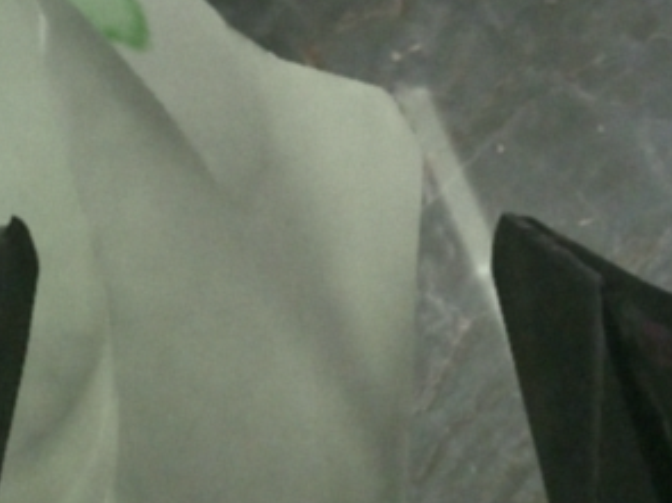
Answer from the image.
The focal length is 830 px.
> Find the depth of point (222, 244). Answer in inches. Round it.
4 in, roughly.
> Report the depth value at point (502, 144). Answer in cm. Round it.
The camera is 26 cm from point (502, 144).
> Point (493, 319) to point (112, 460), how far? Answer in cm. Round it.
roughly 13 cm
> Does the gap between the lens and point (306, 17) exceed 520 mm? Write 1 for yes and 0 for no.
0
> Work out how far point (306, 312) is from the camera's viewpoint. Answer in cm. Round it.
About 10 cm from the camera.
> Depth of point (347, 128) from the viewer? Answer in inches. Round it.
4 in from the camera.
